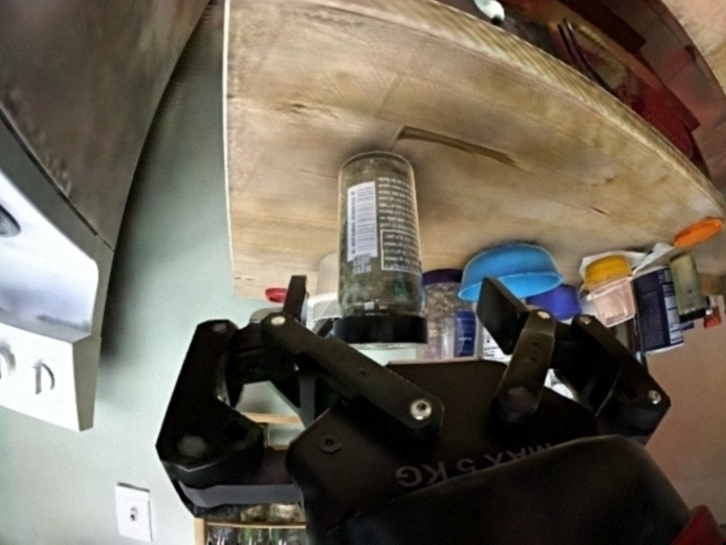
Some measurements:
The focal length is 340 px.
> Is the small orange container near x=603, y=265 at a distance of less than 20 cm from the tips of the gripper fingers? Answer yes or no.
no
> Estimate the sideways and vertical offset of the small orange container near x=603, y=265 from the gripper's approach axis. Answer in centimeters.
31.4 cm right, 6.0 cm down
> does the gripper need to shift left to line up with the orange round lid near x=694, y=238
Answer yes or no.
no
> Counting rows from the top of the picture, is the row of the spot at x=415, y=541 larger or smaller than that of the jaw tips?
larger
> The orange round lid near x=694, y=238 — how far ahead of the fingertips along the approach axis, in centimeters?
9.3 cm
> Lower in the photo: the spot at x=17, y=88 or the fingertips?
the fingertips
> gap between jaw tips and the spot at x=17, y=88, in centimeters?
33.1 cm
